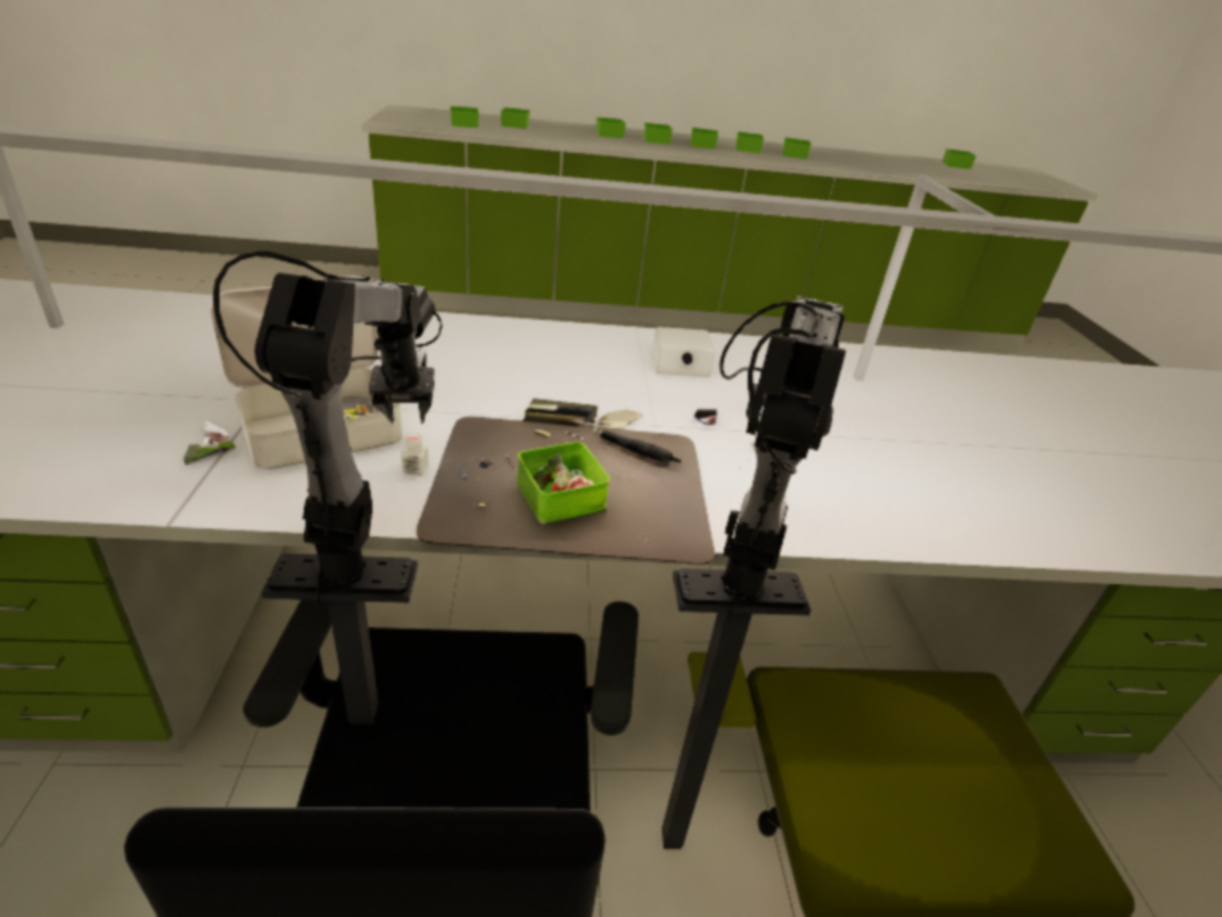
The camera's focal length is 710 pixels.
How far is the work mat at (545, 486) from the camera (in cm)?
133.4
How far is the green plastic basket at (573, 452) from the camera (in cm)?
129.9
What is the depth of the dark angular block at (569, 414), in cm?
155.4
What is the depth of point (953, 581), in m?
2.012
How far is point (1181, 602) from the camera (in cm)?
148.7
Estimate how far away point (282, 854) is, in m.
0.584
